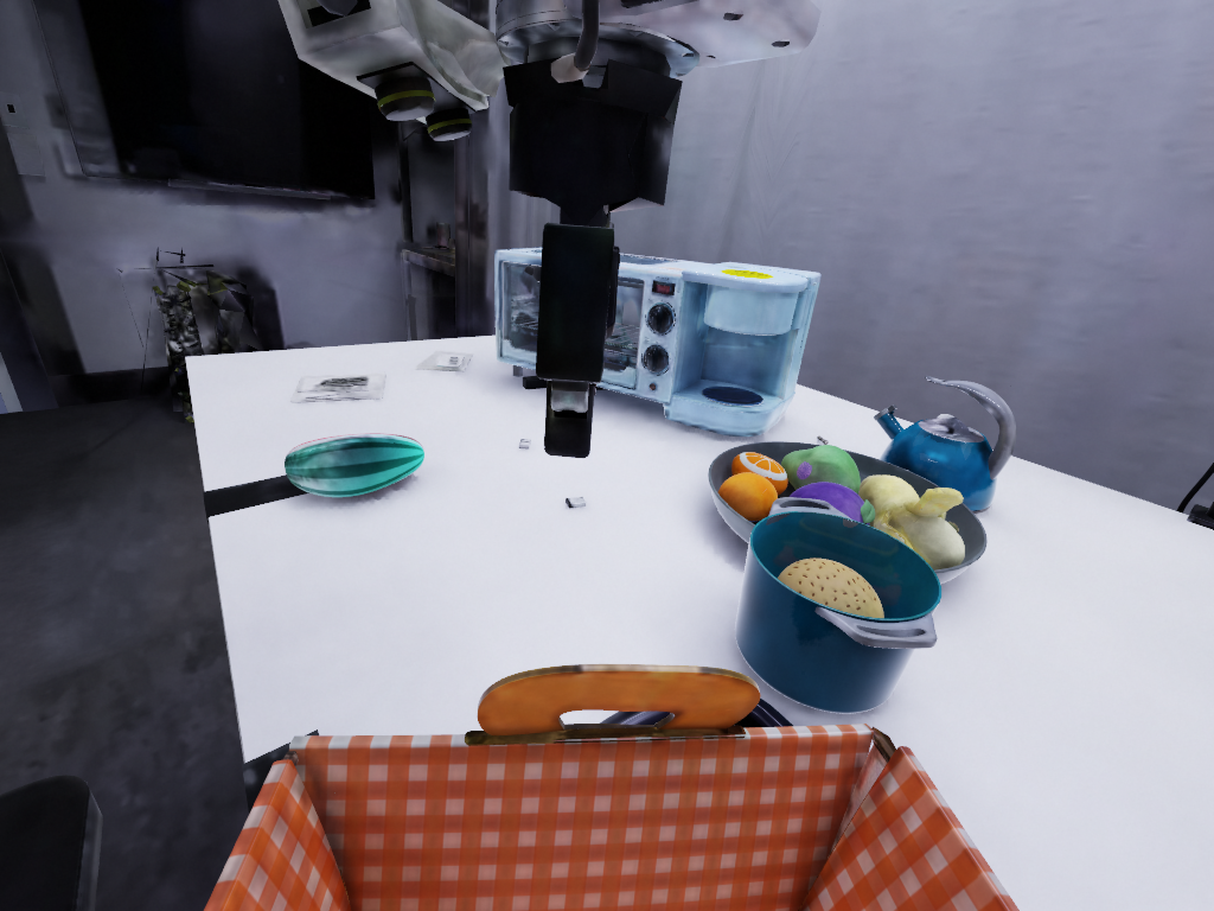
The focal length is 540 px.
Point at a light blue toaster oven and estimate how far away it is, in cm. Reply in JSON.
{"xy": [727, 371], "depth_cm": 81.1}
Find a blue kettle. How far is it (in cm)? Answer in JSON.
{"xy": [967, 459], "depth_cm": 57.2}
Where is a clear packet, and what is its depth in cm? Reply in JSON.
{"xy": [368, 389], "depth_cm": 78.1}
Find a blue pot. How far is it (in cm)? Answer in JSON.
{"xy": [874, 662], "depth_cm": 30.4}
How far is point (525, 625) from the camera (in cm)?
37.7
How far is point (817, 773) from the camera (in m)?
0.171
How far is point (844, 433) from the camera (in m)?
0.786
